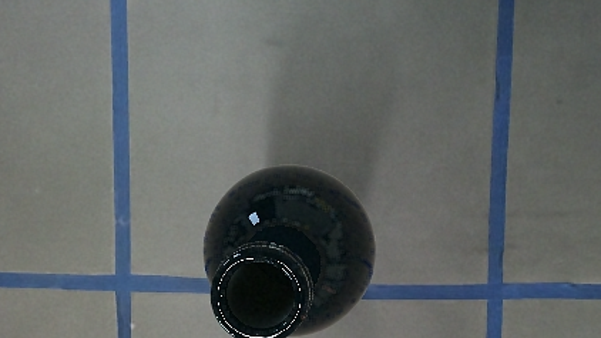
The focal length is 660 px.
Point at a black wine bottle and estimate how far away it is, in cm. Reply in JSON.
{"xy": [291, 257], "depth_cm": 17.8}
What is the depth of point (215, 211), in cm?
26.4
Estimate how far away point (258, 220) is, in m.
0.243
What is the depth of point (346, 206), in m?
0.259
